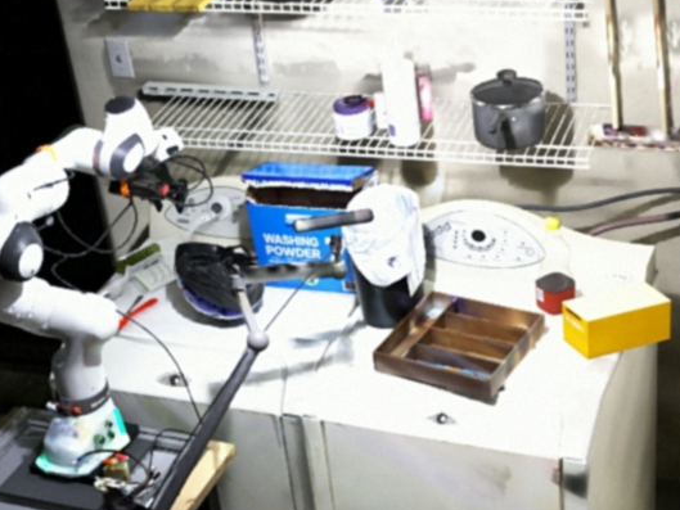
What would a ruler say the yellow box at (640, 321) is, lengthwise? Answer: 0.26m
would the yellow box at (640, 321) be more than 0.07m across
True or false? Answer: True
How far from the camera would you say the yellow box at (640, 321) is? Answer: 3.38m
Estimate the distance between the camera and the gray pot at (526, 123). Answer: 3.57m
